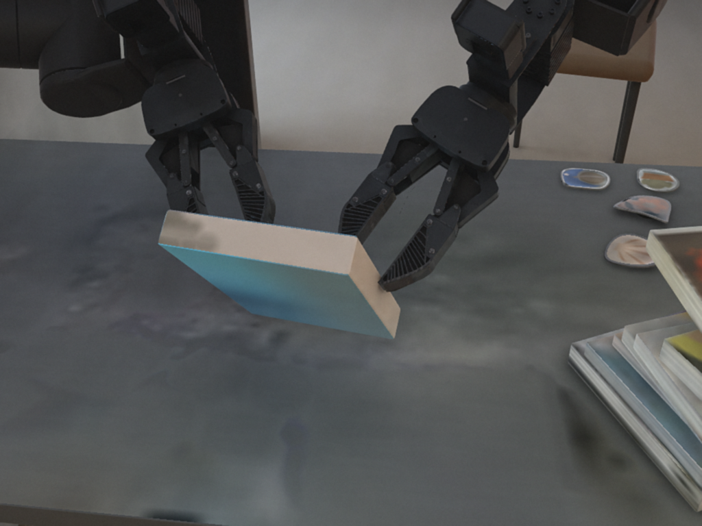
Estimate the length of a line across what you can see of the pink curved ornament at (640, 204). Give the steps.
Real size ~ 5.7 cm
Edge pixels: (621, 200), (670, 212)
Apparent size = sqrt((670 - 621)**2 + (212 - 200)**2) = 50 px
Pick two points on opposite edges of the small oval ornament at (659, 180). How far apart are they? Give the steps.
Real size ~ 5.3 cm
Edge pixels: (636, 176), (679, 185)
Apparent size = sqrt((679 - 636)**2 + (185 - 176)**2) = 44 px
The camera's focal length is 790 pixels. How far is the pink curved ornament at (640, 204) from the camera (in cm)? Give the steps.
Depth = focal length * real size / apparent size = 790 * 5.7 / 50 = 90.1 cm
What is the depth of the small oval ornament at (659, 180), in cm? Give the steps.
Depth = focal length * real size / apparent size = 790 * 5.3 / 44 = 95.2 cm
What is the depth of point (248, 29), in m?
1.145
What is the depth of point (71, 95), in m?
0.730
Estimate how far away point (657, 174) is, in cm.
102.2
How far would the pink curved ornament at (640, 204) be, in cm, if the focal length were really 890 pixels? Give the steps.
Depth = focal length * real size / apparent size = 890 * 5.7 / 50 = 101.5 cm
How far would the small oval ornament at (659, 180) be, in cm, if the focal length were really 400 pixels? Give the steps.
Depth = focal length * real size / apparent size = 400 * 5.3 / 44 = 48.2 cm
